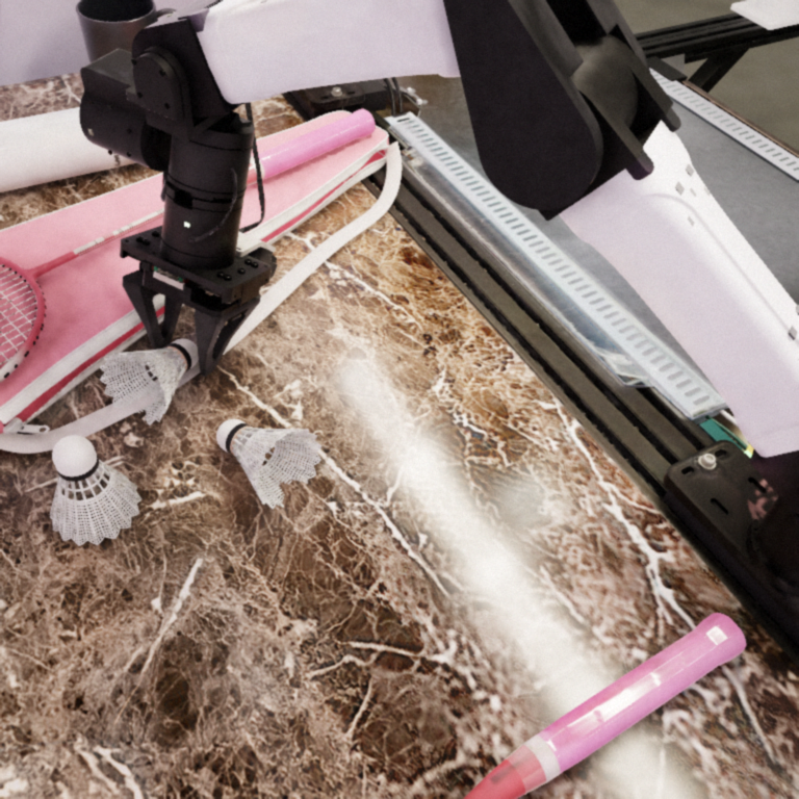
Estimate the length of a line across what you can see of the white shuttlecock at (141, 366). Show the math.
Physical span ≈ 5.2 cm
Opposite edges: (118, 352), (175, 388)
Span in pixels = sqrt((175 - 118)^2 + (388 - 352)^2) = 67 px
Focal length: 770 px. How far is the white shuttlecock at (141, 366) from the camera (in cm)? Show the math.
Depth = focal length * physical span / span in pixels = 770 * 5.2 / 67 = 59.8 cm
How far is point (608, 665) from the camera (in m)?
0.506
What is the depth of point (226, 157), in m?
0.541
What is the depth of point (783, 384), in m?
0.425
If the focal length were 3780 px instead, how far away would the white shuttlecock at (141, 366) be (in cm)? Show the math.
Depth = focal length * physical span / span in pixels = 3780 * 5.2 / 67 = 293.4 cm
